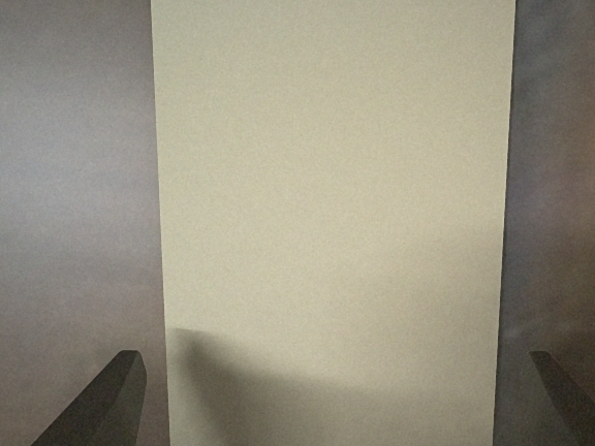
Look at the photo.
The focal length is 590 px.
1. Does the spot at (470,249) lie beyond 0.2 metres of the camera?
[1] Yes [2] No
[2] No
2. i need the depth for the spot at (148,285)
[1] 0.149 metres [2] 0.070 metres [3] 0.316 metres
[1] 0.149 metres
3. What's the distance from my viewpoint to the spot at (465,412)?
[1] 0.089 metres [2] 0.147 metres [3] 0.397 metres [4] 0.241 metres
[2] 0.147 metres
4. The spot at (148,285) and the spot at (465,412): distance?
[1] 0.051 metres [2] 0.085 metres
[2] 0.085 metres
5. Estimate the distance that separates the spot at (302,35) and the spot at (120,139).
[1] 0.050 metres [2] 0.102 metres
[1] 0.050 metres
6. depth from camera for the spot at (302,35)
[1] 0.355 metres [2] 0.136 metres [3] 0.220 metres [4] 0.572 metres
[2] 0.136 metres
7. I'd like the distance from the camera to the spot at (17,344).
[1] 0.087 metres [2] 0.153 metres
[2] 0.153 metres
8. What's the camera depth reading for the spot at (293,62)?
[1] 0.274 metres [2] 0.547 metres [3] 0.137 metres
[3] 0.137 metres
